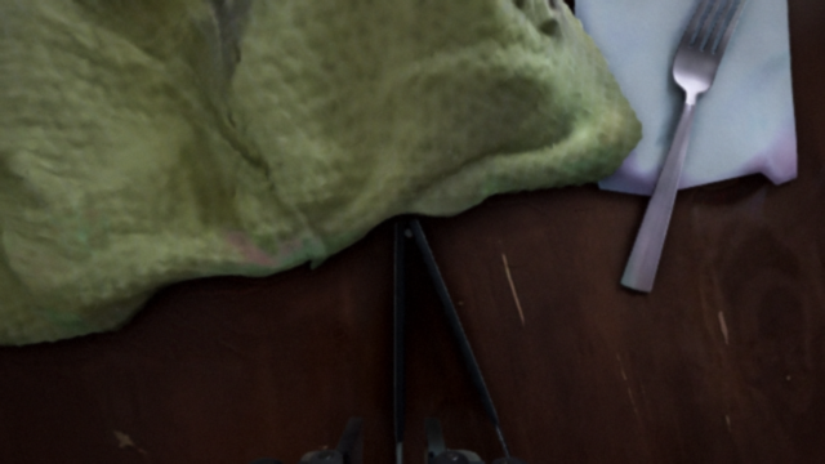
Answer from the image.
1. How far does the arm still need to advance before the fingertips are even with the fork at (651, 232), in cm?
Around 5.8 cm
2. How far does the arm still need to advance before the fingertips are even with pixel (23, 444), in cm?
Around 6.9 cm
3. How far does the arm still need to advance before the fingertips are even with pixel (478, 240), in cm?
Around 6.6 cm
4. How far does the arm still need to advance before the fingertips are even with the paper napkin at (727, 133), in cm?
Around 5.4 cm
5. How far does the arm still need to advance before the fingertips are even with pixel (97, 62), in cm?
Around 3.3 cm
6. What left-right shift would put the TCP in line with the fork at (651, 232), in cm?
15.5 cm right
